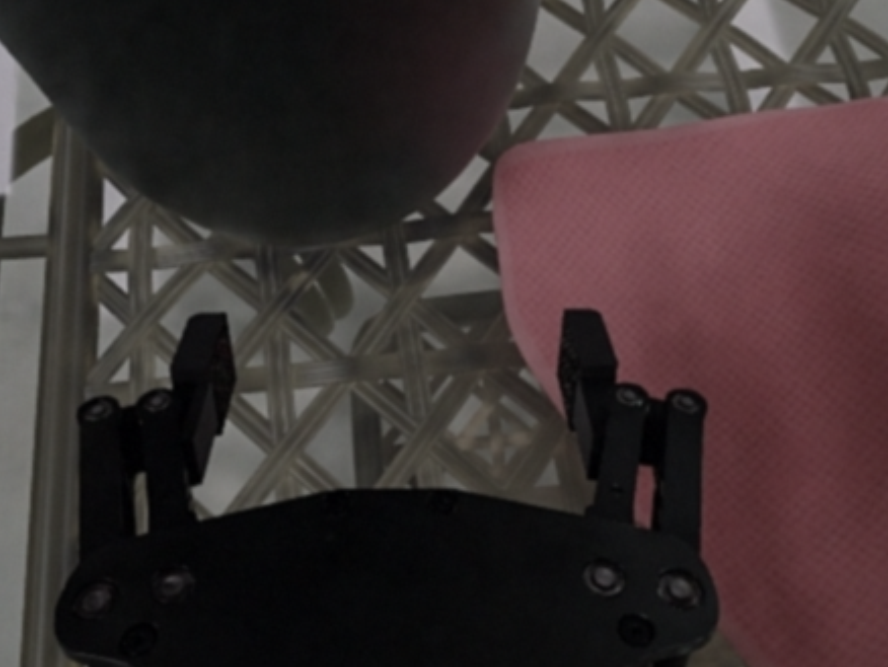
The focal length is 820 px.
To get my fingers lined up with the surface at (700, 140), which way and how far do I move sideways? A rough figure will do.
9 centimetres right.

Compute the distance from the fingertips to the surface at (613, 138). A rough figure will do.
Close to 11 centimetres.

I need the approach-axis distance from the fingertips to the surface at (700, 140). A rough figure will do.
That'd be 8 centimetres.

vertical gripper-frame offset to the surface at (700, 140)? A rough figure will do.
Shift 1 centimetre up to line up.

